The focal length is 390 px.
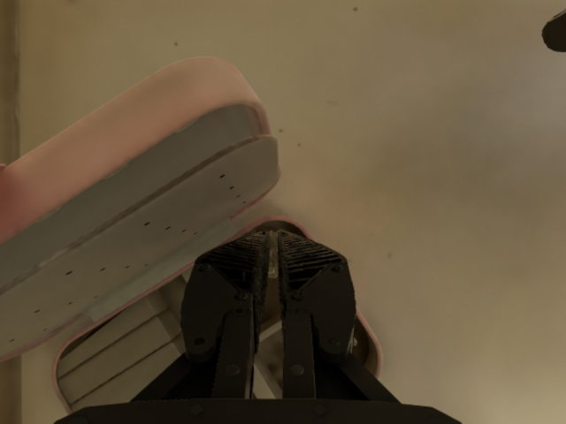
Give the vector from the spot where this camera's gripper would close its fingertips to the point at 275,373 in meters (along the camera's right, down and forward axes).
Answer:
(0.000, 0.081, 0.026)

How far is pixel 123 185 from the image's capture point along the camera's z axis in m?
0.14

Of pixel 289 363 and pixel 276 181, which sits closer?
pixel 289 363

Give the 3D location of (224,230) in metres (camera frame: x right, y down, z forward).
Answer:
(-0.031, 0.010, 0.206)

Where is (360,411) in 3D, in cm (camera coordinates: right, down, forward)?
(1.5, 3.8, 7.5)

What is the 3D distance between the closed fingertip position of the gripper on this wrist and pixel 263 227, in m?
0.03

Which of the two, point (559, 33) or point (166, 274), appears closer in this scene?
point (559, 33)

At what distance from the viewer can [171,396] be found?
103 mm

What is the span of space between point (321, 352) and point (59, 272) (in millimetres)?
80

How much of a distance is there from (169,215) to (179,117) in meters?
0.04

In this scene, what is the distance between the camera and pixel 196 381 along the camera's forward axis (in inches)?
4.35

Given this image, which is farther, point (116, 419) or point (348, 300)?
point (348, 300)

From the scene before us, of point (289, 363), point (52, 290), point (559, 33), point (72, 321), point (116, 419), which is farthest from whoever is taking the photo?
point (72, 321)

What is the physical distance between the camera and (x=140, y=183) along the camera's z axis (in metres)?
0.15

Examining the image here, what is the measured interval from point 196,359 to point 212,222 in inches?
3.56

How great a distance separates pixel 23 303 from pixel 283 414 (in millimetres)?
96

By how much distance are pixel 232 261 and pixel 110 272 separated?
49 millimetres

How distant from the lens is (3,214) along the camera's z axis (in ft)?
0.33

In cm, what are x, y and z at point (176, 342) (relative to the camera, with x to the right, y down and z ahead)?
(-5.8, 7.1, 21.2)

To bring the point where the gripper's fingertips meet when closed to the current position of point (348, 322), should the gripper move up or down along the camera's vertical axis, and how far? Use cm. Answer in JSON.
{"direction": "down", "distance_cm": 2.0}

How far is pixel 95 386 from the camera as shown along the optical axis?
20.8 cm

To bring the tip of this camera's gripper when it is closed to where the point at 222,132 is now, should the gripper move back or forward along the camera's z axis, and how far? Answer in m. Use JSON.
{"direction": "back", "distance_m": 0.051}

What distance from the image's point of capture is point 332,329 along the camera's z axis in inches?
4.65

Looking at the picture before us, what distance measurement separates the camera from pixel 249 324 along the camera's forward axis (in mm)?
120

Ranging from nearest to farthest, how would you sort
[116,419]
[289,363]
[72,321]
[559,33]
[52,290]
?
1. [116,419]
2. [289,363]
3. [52,290]
4. [559,33]
5. [72,321]

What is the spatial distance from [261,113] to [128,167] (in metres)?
0.05

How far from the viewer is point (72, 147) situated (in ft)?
0.33
